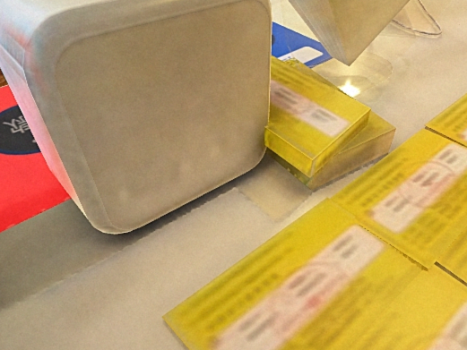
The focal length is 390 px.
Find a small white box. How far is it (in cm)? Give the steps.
Location: (164, 54)
Edge pixels: (27, 125), (271, 6)
Apparent size = √((271 - 27)² + (125 - 6)²) = 271 px
Real size ≈ 9.4 cm
Distance = focal length · real size / apparent size = 390 · 9.4 / 271 = 13.5 cm
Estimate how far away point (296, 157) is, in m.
0.171
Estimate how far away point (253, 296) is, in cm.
14.6
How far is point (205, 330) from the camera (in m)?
0.136
